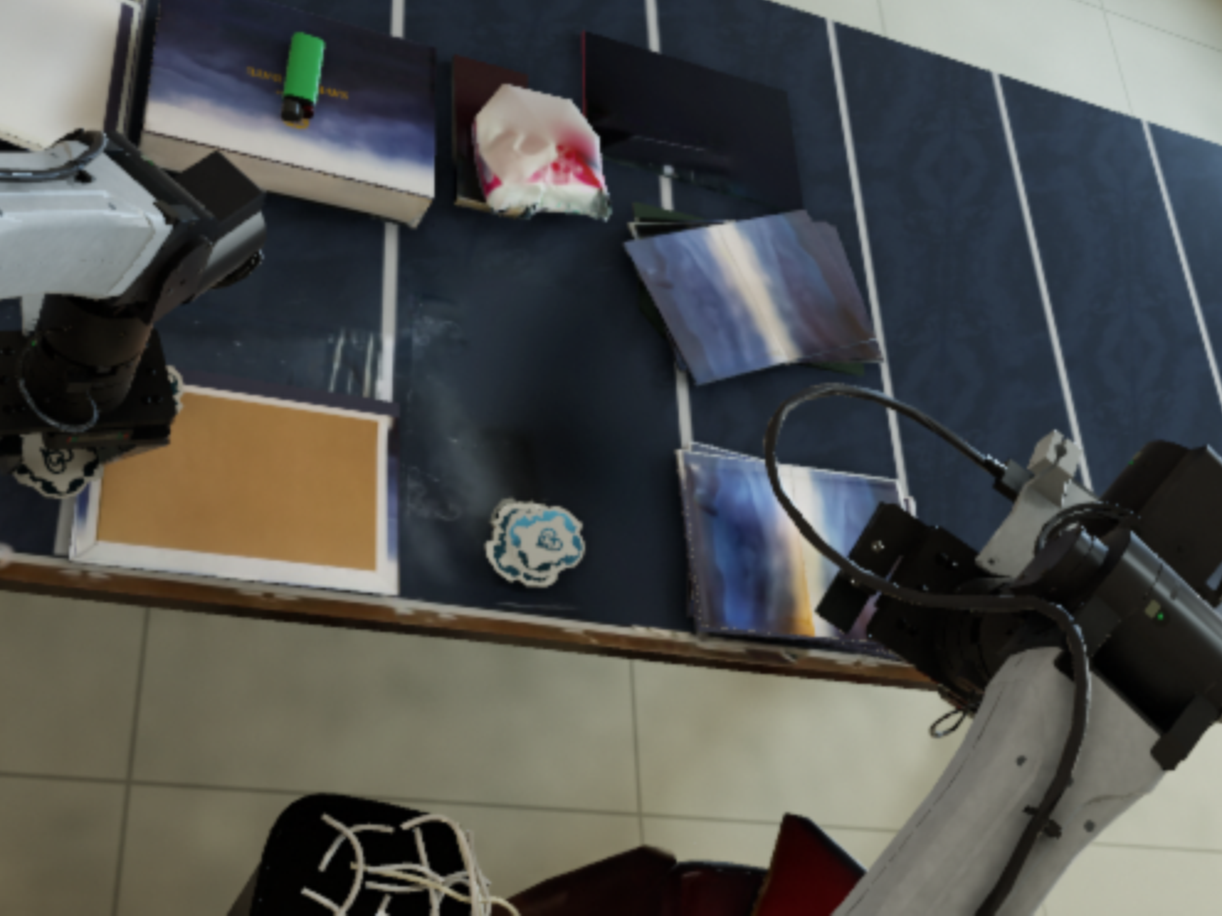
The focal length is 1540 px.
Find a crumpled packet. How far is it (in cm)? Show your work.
Location: (541, 171)
Edge pixels: (474, 150), (599, 154)
Apparent size = √((599 - 474)² + (154 - 150)²) = 125 px
Real size ≈ 10.8 cm
Depth = focal length × real size / apparent size = 1540 × 10.8 / 125 = 133.1 cm
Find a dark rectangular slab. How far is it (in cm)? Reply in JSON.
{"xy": [677, 129], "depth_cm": 140.6}
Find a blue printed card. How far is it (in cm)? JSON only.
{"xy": [746, 285], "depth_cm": 133.9}
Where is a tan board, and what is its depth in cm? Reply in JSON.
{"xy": [233, 517], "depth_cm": 103.3}
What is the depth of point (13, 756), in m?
1.52
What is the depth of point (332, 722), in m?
1.68
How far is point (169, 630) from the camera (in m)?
1.65
